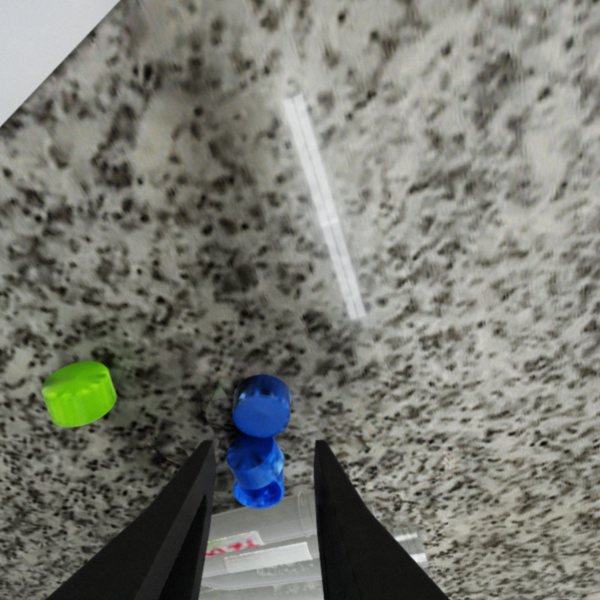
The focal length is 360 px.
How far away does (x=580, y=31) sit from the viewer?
0.09 m

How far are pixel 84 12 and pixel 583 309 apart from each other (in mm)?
169

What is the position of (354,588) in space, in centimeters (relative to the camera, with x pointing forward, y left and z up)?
(6.0, -0.9, -4.9)

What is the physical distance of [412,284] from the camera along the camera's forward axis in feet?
0.40

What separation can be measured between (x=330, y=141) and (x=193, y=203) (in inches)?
1.70

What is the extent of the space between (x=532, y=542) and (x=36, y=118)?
0.27 meters

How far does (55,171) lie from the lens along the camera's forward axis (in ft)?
0.33

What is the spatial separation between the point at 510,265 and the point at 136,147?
0.391 feet

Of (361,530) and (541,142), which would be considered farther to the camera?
(541,142)

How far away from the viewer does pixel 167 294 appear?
0.387 ft

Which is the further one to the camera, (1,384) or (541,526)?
(541,526)

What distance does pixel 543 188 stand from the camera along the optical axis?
0.11 m

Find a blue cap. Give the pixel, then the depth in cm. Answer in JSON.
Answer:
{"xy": [269, 393], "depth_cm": 12.6}

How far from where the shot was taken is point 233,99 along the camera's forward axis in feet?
0.31

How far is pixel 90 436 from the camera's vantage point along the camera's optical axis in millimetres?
143

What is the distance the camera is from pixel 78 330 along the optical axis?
122 millimetres

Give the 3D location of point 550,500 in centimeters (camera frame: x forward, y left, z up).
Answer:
(17.2, -11.6, -9.4)

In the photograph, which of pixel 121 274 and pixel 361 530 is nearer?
pixel 361 530
